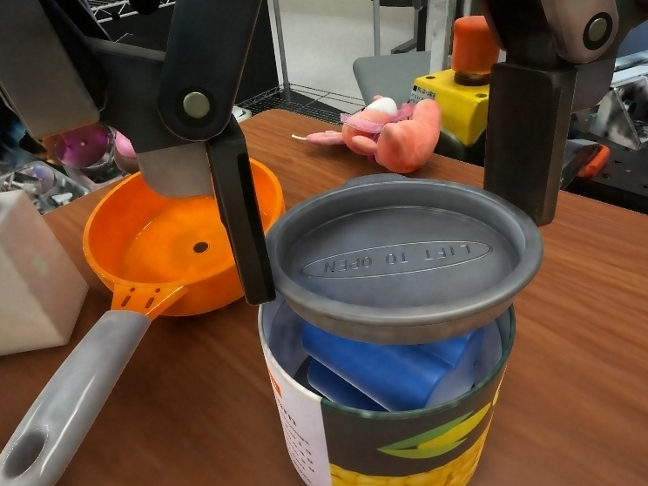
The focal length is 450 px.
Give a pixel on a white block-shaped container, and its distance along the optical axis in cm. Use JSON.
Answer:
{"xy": [3, 256], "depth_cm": 15.8}

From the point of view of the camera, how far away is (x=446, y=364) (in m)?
0.114

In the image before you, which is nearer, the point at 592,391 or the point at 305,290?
the point at 305,290

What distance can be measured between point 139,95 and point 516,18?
0.271ft

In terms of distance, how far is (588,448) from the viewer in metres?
0.137

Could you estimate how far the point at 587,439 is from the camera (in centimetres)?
13.9

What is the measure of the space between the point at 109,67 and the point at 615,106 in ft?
1.261

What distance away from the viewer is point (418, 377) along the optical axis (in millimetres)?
110

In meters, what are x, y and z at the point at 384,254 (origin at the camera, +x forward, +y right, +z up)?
(0.116, 0.016, -0.003)

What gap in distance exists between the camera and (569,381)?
6.10 inches

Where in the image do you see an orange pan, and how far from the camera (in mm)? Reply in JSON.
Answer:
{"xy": [155, 260], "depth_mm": 217}

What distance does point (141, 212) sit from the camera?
233 millimetres

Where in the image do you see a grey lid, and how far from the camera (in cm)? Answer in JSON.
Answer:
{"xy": [423, 231], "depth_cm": 12.4}

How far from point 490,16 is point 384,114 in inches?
6.62

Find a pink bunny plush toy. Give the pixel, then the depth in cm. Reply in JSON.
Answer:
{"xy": [366, 131], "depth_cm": 26.9}

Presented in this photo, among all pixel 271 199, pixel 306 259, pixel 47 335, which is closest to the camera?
pixel 306 259

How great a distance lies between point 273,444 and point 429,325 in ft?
0.283

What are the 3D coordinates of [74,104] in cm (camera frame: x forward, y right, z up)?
(6.6, -3.7, 2.0)

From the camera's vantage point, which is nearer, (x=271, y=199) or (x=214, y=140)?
(x=214, y=140)

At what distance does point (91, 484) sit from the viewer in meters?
0.141

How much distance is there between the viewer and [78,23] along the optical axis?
3.20 inches
